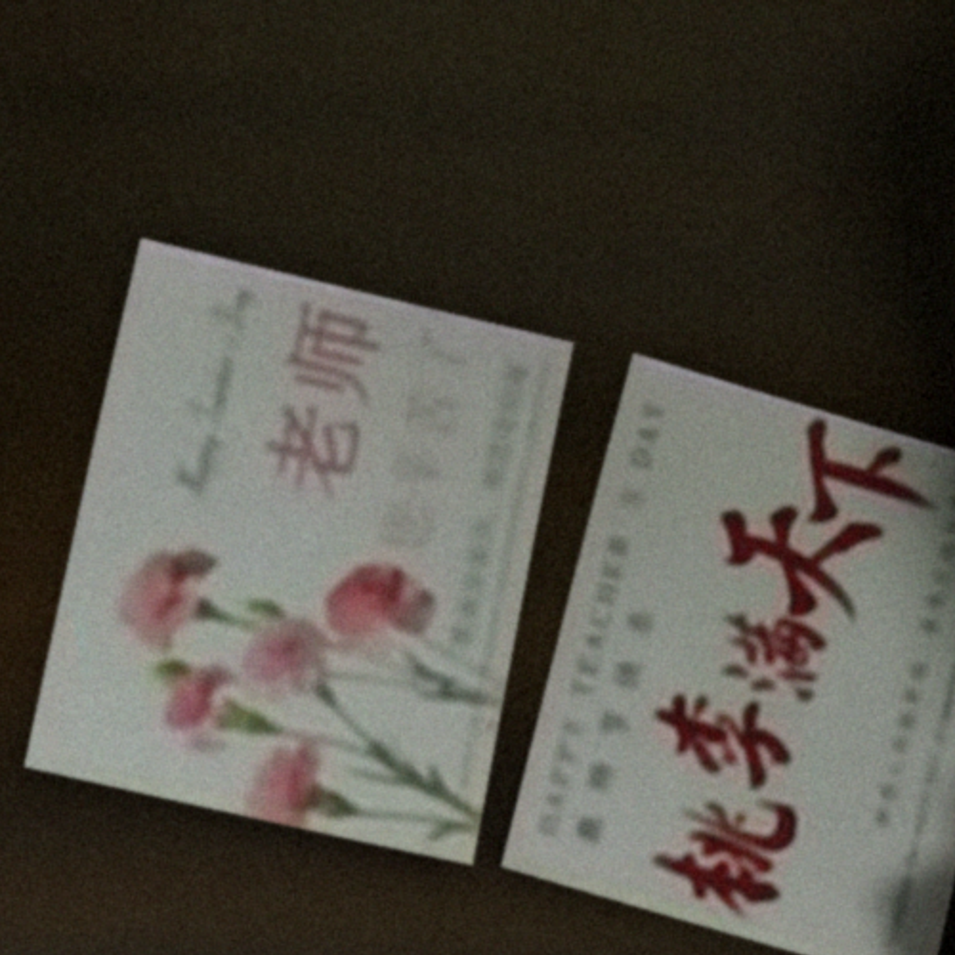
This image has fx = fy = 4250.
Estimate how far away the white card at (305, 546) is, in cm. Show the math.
True size ≈ 11.0 cm
Edges: (247, 817), (361, 292)
Size in pixels = √((361 − 247)² + (817 − 292)²) = 537 px
Depth = focal length × true size ÷ size in pixels = 4250 × 11.0 ÷ 537 = 87.1 cm
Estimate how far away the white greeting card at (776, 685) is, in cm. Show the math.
True size ≈ 11.0 cm
Edges: (713, 930), (846, 418)
Size in pixels = √((846 − 713)² + (930 − 418)²) = 529 px
Depth = focal length × true size ÷ size in pixels = 4250 × 11.0 ÷ 529 = 88.4 cm
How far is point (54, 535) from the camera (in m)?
0.844
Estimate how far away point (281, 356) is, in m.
0.856
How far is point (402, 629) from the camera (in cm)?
85.1
